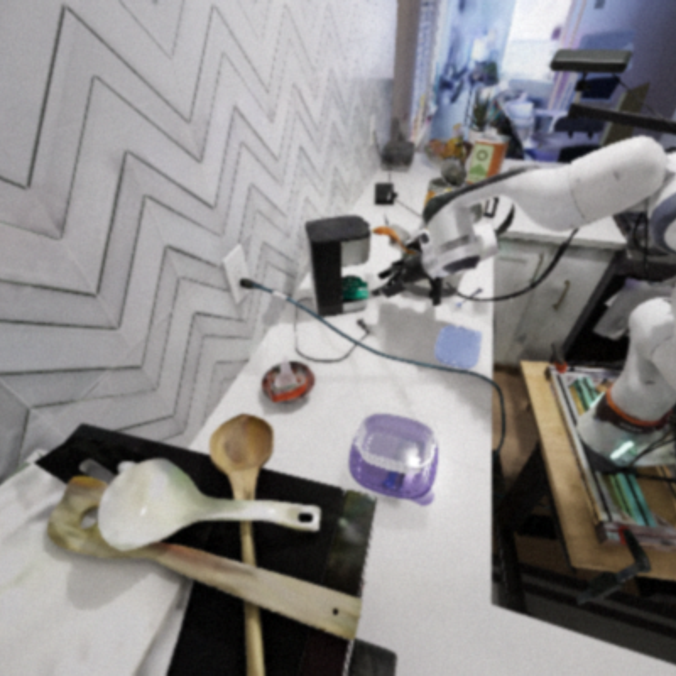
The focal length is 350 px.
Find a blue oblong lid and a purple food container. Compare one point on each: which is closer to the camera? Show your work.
Blue oblong lid: pixel (467, 348), depth ≈ 96.9 cm
Purple food container: pixel (384, 479), depth ≈ 66.3 cm
Depths: 66.3 < 96.9
Closer to the camera: purple food container
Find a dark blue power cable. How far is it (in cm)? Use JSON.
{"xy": [274, 313], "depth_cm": 88.8}
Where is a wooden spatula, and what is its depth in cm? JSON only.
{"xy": [284, 592], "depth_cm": 28.1}
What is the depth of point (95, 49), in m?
0.429
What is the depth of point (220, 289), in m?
0.768
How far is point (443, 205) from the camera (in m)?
0.756
